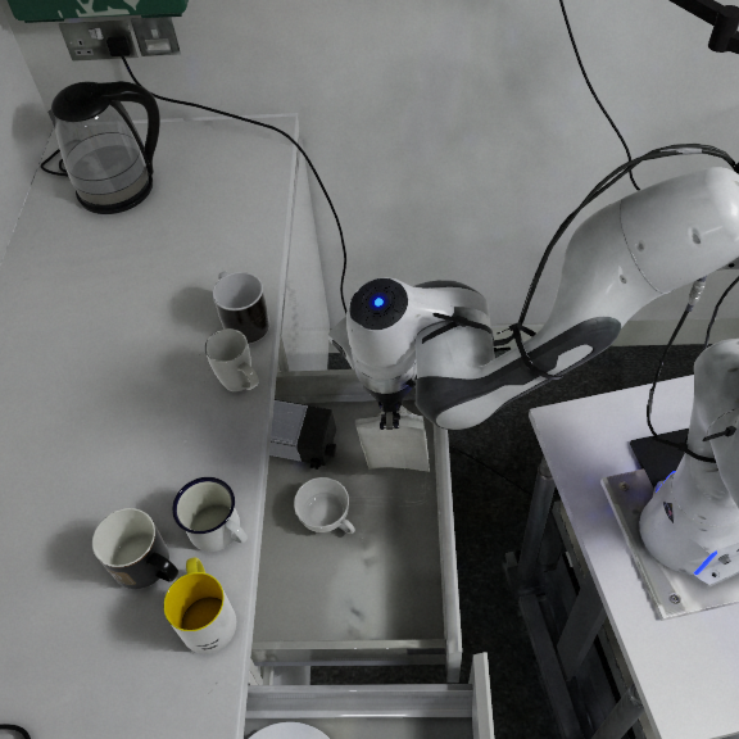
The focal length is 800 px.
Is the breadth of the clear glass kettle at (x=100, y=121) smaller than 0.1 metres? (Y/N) N
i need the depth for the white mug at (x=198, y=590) Approximately 1.14 metres
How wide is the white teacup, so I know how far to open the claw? Approximately 0.10 metres
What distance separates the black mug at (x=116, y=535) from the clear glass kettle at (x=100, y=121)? Approximately 0.81 metres
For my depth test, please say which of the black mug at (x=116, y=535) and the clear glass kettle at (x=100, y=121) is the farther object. The clear glass kettle
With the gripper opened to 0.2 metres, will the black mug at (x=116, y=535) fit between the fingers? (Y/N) Y
